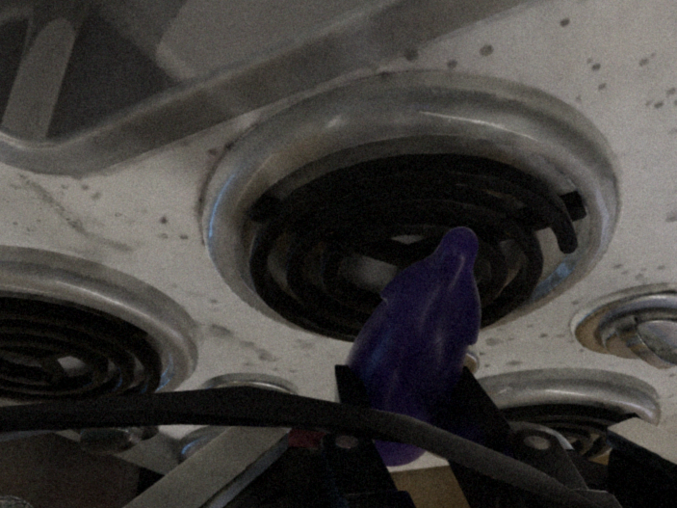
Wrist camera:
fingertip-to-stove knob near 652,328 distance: 13.6 cm
